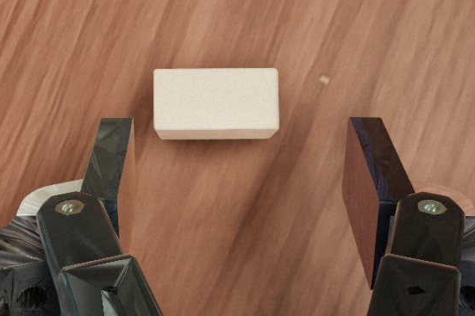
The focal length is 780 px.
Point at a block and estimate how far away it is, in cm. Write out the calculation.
Pixel: (212, 101)
Edges: (153, 103), (278, 103)
Apparent size = 278 - 153 = 125 px
Actual size ≈ 2.9 cm
Depth = focal length · actual size / apparent size = 780 · 2.9 / 125 = 18.1 cm
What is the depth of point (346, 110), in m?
0.21
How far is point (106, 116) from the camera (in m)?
0.21
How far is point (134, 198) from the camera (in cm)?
18.0
